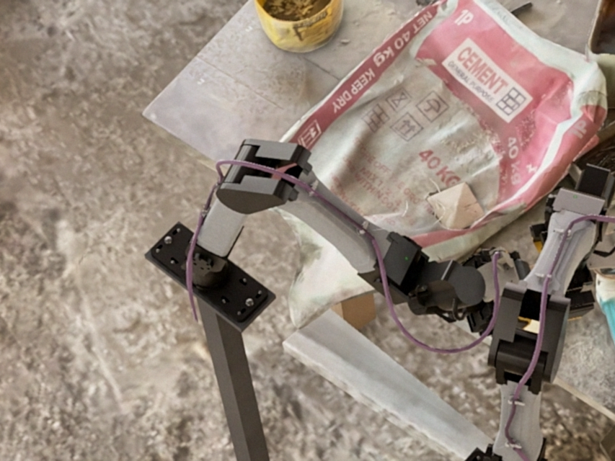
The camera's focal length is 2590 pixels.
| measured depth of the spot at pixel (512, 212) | 407 cm. |
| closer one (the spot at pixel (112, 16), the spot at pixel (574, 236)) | The spot at pixel (574, 236). |
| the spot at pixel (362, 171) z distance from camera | 416 cm. |
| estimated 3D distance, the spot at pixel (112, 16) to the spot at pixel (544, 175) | 146 cm. |
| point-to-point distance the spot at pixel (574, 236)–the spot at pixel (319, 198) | 37 cm. |
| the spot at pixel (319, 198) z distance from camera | 367 cm. |
